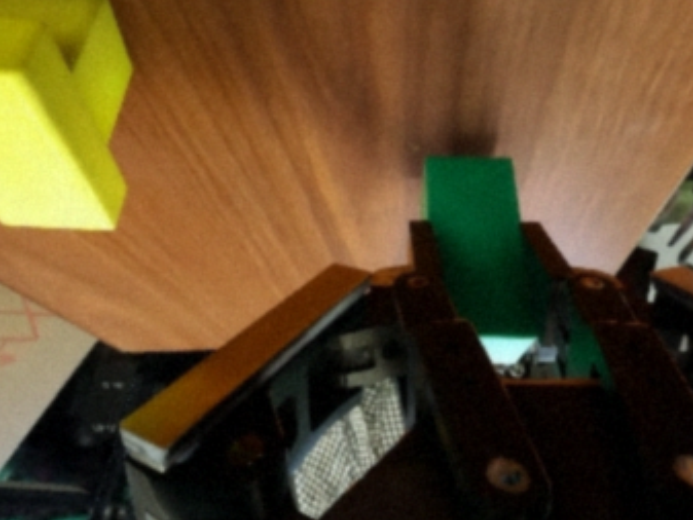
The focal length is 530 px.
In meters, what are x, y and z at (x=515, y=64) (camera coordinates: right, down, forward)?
(0.050, -0.058, 0.145)

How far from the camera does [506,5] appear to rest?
0.126m

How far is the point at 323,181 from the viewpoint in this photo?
0.205 metres

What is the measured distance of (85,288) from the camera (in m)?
0.312

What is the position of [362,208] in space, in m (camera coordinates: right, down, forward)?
(0.008, -0.025, 0.223)

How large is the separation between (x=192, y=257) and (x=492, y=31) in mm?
189

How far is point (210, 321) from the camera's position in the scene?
0.362 metres

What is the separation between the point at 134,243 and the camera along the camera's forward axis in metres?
0.258

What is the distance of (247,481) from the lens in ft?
0.262

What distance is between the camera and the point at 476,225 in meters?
0.161

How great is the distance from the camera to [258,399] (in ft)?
0.305

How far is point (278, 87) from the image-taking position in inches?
6.17

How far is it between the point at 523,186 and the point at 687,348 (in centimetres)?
10.1

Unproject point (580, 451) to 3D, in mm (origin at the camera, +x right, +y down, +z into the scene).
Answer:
(36, 28, 84)
